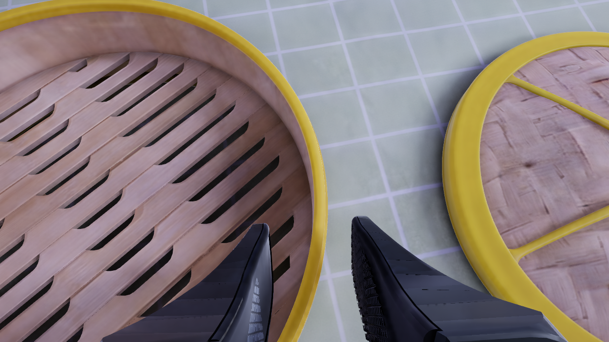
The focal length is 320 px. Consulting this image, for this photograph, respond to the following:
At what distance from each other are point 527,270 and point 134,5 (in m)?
0.24

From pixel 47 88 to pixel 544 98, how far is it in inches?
11.55

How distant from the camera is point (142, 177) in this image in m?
0.17

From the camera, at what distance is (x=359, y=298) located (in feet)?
0.33

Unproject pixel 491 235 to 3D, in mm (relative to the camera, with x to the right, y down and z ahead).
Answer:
(101, 35, 175)

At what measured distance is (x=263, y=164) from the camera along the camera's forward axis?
177 millimetres

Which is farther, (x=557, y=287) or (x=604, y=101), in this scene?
(x=604, y=101)

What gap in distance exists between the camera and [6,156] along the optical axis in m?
0.17

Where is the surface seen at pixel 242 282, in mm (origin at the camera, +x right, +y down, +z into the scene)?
(-14, 26, 74)

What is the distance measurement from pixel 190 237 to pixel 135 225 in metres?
0.03

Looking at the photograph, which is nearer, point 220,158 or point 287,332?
point 287,332

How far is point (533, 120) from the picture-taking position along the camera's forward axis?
0.19 m

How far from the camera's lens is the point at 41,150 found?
0.18 metres

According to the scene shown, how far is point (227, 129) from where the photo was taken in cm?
18.3

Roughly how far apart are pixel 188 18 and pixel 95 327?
153mm

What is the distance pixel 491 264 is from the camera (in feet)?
0.56

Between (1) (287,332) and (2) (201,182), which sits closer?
(1) (287,332)

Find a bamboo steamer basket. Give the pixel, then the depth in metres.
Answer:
(113,34), 0.184 metres
